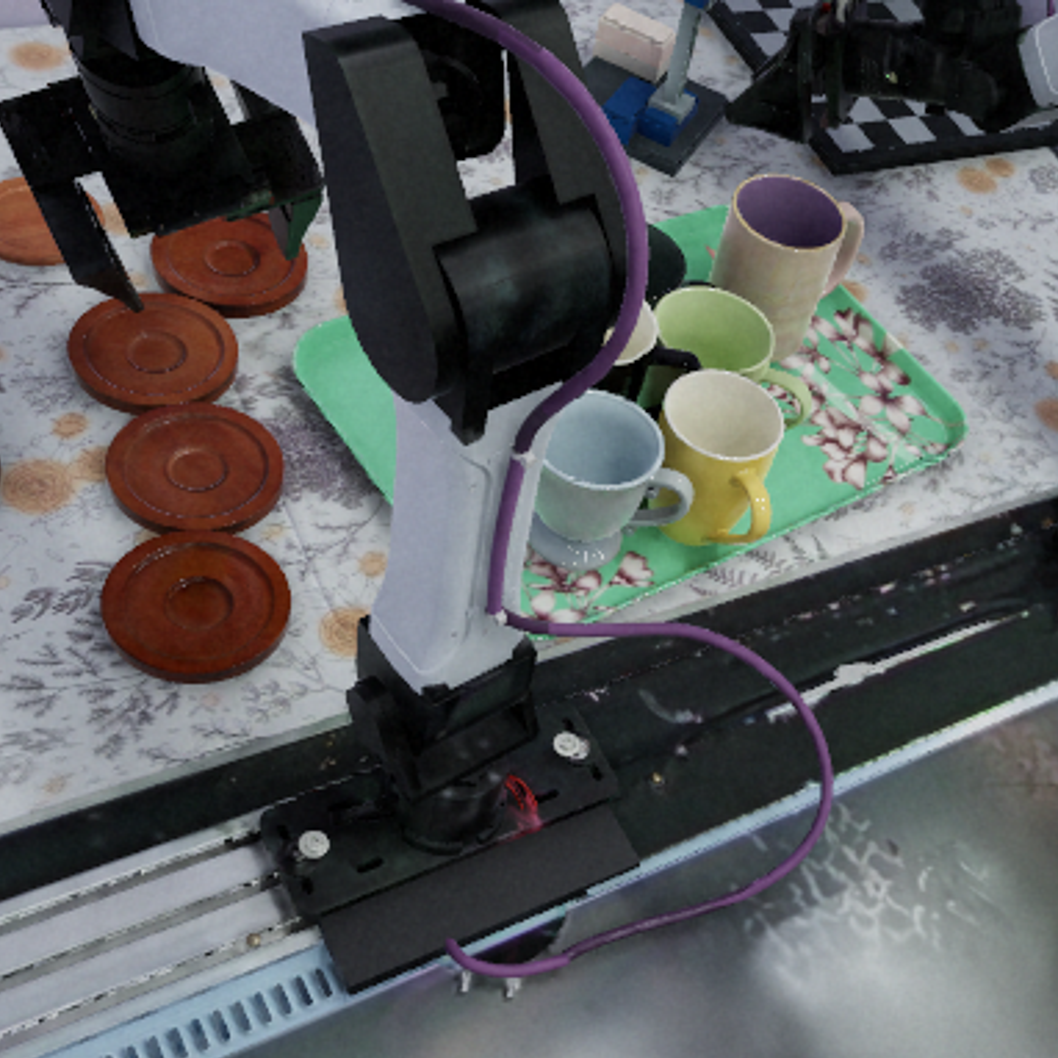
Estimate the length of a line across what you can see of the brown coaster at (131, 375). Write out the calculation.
Real size ≈ 11.1 cm
Opposite edges: (69, 364), (237, 338)
Size in the image = √((237 - 69)² + (364 - 338)²) = 170 px
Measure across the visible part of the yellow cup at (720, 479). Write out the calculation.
Real size ≈ 11.6 cm
Opposite edges: (720, 371), (720, 545)
Size in the image = 545 - 371 = 174 px
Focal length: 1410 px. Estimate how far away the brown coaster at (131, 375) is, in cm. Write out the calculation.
Depth = focal length × real size / size in the image = 1410 × 11.1 / 170 = 92.1 cm
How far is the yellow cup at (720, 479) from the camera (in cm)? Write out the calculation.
Depth = focal length × real size / size in the image = 1410 × 11.6 / 174 = 94.0 cm
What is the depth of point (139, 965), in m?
0.740
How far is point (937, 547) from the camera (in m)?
1.065
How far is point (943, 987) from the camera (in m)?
0.836
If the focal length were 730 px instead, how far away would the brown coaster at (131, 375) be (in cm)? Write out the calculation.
Depth = focal length × real size / size in the image = 730 × 11.1 / 170 = 47.7 cm
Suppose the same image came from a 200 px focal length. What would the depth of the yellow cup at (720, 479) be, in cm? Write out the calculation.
Depth = focal length × real size / size in the image = 200 × 11.6 / 174 = 13.3 cm
